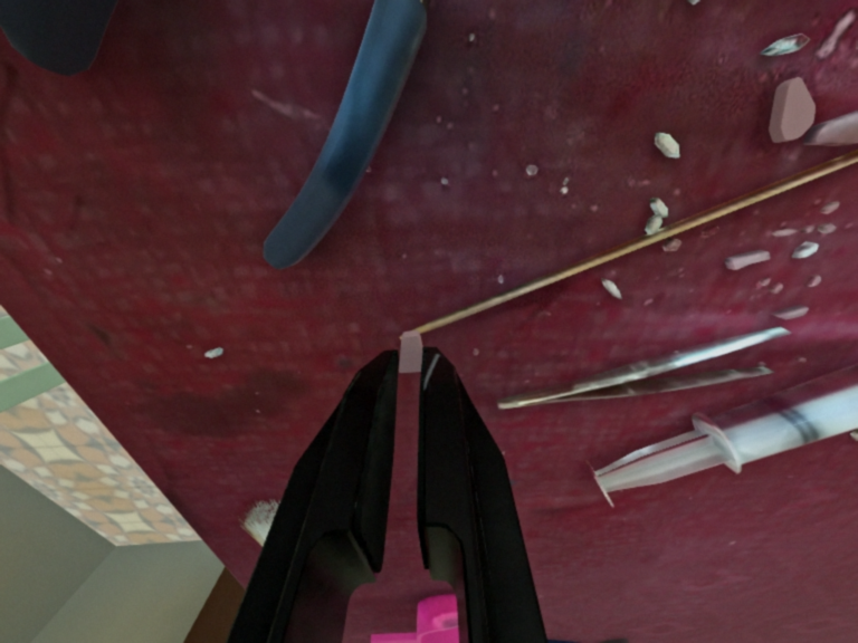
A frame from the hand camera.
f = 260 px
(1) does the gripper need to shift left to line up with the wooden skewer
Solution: no
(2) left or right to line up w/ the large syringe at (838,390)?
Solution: right
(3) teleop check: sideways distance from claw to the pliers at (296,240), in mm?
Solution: 39 left
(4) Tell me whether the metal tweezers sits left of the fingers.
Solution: no
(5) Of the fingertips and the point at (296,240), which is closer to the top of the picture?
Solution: the point at (296,240)
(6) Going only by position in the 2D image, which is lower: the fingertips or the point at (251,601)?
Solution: the point at (251,601)
